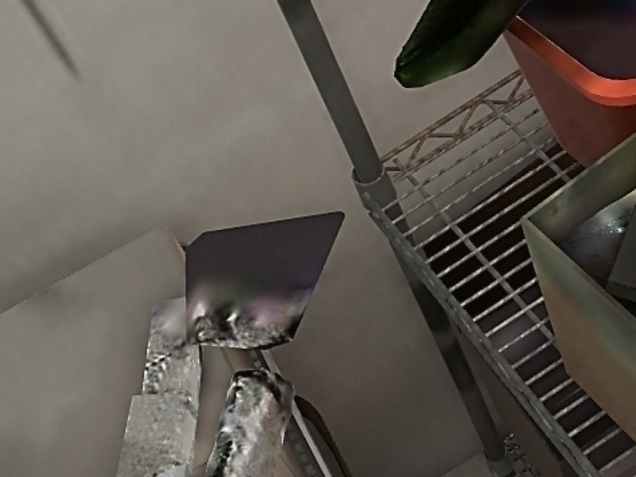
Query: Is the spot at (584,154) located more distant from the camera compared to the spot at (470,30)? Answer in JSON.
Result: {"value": true}
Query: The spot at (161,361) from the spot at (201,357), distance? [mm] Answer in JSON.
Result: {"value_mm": 33}
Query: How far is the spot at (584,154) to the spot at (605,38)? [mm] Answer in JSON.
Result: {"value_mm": 151}
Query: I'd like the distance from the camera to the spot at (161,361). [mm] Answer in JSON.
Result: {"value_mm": 971}
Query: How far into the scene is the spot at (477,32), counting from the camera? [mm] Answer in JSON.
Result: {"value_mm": 903}
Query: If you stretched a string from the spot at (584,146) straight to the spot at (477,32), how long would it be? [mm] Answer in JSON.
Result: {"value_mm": 185}
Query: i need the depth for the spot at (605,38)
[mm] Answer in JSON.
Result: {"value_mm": 926}
